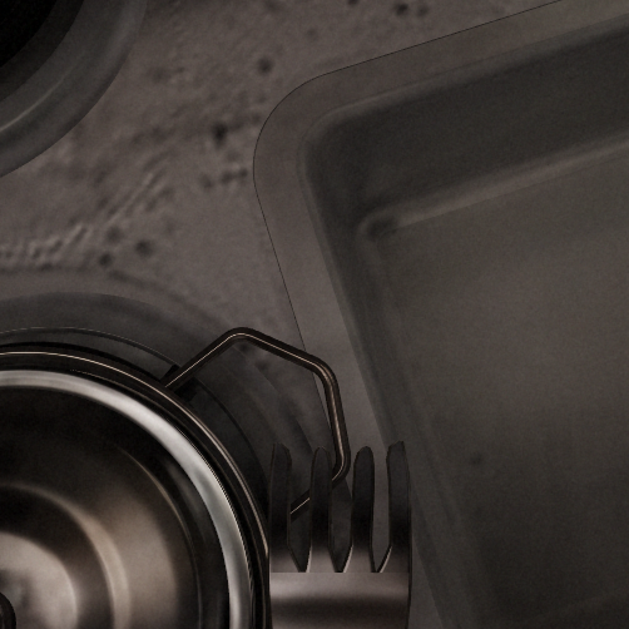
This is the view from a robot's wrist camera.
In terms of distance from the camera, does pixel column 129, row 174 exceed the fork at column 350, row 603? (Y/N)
Y
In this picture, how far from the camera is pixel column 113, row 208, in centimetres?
~22.6 cm
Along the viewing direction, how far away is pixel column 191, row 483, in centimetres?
~16.0 cm
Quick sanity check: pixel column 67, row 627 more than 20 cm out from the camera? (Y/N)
N
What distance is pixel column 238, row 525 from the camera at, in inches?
~6.2 in
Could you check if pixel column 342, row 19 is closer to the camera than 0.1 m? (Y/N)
N
